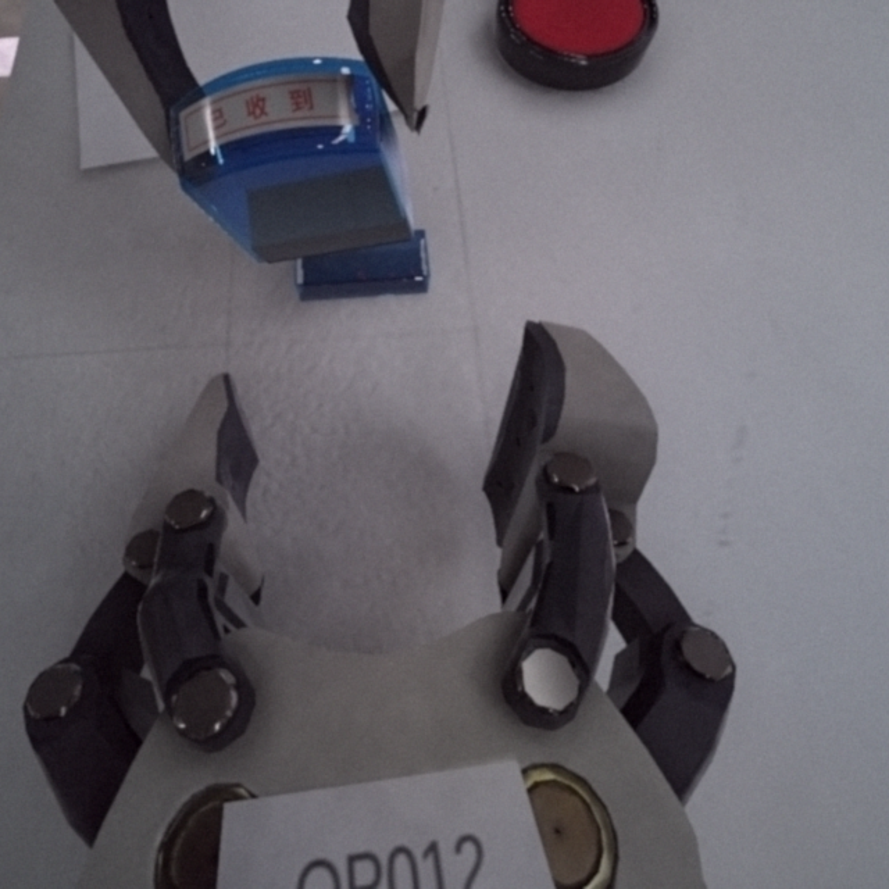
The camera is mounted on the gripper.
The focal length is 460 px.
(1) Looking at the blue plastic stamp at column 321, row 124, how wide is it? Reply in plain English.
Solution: Looks like 4.9 cm.
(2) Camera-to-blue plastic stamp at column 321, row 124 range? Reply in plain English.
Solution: Looks like 8.9 cm.
